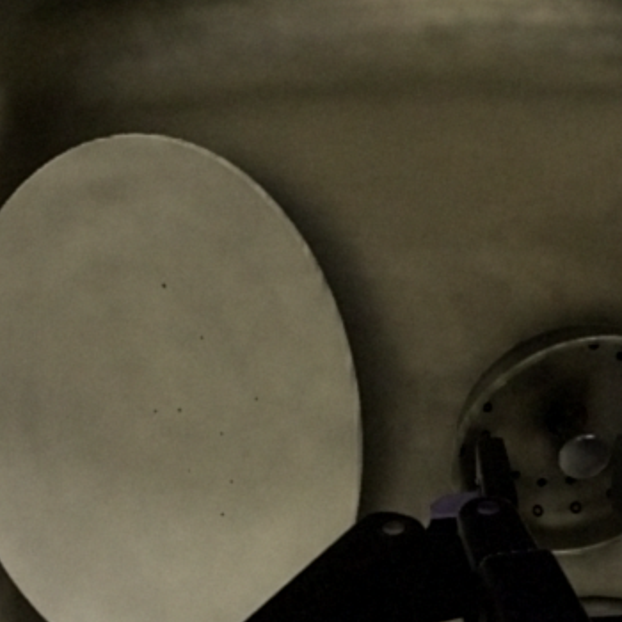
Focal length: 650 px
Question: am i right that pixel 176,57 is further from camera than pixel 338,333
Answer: yes

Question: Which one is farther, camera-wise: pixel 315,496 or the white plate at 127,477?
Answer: Seen from the camera, of pixel 315,496 and the white plate at 127,477 the further one is the white plate at 127,477.

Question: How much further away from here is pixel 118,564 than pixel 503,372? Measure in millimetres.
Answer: Pixel 118,564 sits deeper in the scene than pixel 503,372, by 119mm.

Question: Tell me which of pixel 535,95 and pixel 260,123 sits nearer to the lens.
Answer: Comparing how far pixel 535,95 and pixel 260,123 are from the camera, the nearer is pixel 535,95.

